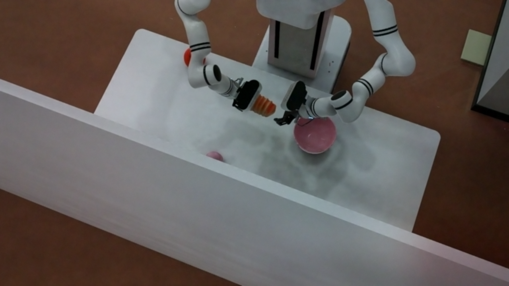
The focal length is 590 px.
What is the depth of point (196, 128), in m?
2.12
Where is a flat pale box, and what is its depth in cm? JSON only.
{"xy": [473, 50], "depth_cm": 301.1}
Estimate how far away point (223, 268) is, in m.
2.13
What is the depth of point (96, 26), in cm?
310.3
